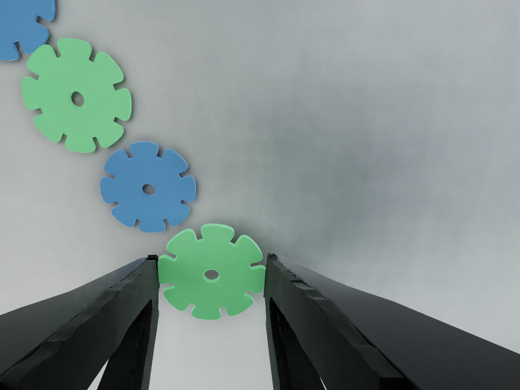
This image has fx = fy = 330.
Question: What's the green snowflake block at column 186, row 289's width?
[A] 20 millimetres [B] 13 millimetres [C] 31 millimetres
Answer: [C]

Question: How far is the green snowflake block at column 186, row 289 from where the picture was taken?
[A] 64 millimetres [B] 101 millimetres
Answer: [B]

